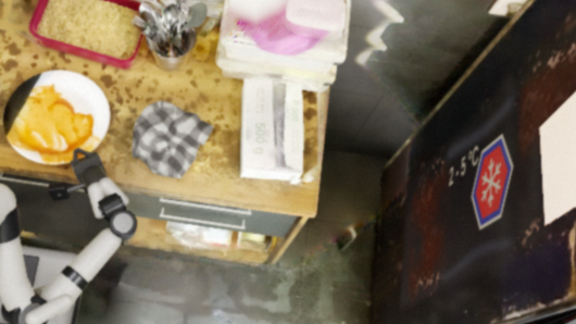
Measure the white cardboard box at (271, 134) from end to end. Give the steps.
True size ≈ 25.8 cm
Edge pixels: (271, 79), (271, 179)
Size in the image = 179 − 79 = 100 px
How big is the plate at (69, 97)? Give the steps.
True size ≈ 26.4 cm
Edge pixels: (8, 141), (103, 93)
Size in the image = √((103 − 8)² + (141 − 93)²) = 106 px
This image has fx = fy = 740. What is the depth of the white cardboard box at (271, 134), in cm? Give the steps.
Distance from the camera = focal length × true size ÷ size in the image = 740 × 25.8 ÷ 100 = 190.9 cm
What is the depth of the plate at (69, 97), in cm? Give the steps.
Distance from the camera = focal length × true size ÷ size in the image = 740 × 26.4 ÷ 106 = 184.3 cm
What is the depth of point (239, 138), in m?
1.949
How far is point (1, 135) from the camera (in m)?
1.872
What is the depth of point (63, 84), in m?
1.916
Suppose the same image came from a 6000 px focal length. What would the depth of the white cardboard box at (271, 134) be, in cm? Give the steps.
Distance from the camera = focal length × true size ÷ size in the image = 6000 × 25.8 ÷ 100 = 1548.0 cm
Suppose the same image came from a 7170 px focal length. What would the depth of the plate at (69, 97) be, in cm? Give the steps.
Distance from the camera = focal length × true size ÷ size in the image = 7170 × 26.4 ÷ 106 = 1785.7 cm
